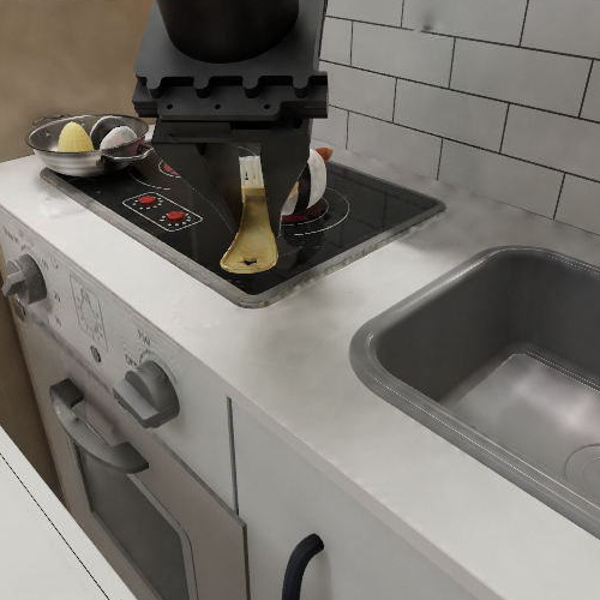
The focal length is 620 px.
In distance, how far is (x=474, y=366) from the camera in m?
0.387

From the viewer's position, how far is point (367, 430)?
267 mm

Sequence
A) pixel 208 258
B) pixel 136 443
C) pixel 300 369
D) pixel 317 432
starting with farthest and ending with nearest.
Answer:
pixel 136 443, pixel 208 258, pixel 300 369, pixel 317 432

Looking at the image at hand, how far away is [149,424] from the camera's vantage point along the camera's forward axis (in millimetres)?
351

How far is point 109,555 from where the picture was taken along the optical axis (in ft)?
2.120

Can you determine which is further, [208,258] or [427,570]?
[208,258]

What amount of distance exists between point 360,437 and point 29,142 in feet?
1.166

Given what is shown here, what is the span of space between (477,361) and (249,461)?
0.157 metres

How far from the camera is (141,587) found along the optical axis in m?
0.595

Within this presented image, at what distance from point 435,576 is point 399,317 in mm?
129

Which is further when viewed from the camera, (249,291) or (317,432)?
(249,291)

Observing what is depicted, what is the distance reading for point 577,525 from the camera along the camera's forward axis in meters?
0.229

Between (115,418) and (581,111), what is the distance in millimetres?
379

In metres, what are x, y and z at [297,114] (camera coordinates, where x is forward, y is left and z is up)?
(0.247, 0.001, 0.075)

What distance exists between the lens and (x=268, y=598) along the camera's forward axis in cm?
37.5

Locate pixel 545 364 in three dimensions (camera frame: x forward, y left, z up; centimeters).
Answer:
(40.2, -15.6, -4.1)

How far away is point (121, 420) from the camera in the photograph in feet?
1.460

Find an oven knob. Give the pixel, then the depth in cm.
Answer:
(155, 389), 35.1 cm
